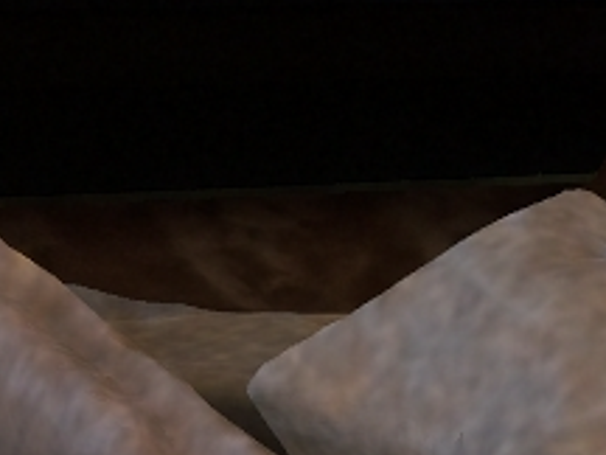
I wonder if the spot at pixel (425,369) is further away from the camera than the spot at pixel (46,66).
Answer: no
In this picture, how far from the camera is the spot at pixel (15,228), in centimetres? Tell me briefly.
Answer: 35.2 cm, roughly.
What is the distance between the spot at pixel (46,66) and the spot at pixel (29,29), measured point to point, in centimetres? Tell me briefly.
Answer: The distance is about 1.1 cm.
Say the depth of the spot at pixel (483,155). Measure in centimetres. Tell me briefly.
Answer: It's about 36.4 cm away.
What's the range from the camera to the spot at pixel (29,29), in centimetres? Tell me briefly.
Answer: Depth: 31.9 cm.
